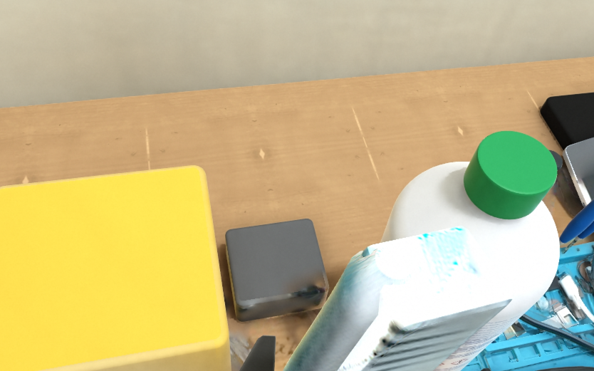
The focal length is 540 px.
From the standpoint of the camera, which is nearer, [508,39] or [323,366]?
[323,366]

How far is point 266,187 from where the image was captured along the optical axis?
18.46 inches

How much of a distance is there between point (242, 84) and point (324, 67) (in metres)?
0.084

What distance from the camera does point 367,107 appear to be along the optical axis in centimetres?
53.5

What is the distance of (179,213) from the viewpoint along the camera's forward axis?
32.3 centimetres

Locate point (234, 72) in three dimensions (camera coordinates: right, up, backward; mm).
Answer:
(-60, 109, -520)

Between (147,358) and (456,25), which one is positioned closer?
(147,358)

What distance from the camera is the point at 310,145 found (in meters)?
0.501

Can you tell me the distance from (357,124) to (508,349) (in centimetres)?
24.4

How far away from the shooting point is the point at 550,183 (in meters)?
0.207

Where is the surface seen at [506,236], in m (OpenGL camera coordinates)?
(0.089, -0.022, -0.224)

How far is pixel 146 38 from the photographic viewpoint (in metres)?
0.468

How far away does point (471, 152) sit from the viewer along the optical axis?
51.2 cm

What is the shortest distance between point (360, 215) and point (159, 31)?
234 mm

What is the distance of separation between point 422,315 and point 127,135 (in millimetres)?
472

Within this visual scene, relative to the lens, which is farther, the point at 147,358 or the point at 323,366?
the point at 147,358

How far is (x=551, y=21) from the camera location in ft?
1.817
